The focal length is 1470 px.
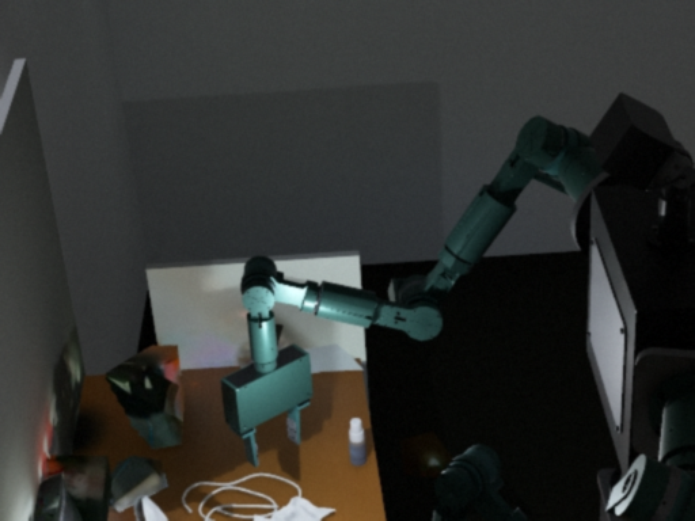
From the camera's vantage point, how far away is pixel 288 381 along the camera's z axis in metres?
2.414

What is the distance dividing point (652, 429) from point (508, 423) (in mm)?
2176

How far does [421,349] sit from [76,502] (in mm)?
1978

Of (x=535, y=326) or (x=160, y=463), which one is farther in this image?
(x=535, y=326)

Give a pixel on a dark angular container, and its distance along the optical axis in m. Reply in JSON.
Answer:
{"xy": [159, 415], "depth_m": 2.757}

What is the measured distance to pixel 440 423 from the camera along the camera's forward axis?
3.990 meters

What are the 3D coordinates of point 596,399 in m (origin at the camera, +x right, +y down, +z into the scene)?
(0.684, 0.382, 4.041)

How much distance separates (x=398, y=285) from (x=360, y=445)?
0.347 meters

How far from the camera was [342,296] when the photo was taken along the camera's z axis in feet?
7.718

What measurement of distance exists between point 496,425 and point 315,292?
1728mm

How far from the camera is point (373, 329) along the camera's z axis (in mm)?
4402

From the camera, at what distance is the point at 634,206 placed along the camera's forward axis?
202.0 centimetres

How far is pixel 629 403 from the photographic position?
1892 mm

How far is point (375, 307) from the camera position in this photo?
7.786ft

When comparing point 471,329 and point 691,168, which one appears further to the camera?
point 471,329

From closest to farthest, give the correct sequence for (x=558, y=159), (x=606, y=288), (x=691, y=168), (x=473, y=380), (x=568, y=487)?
(x=691, y=168) → (x=606, y=288) → (x=558, y=159) → (x=568, y=487) → (x=473, y=380)

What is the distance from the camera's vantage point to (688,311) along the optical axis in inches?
71.10

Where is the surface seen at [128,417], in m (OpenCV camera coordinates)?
(-0.421, 0.301, 2.827)
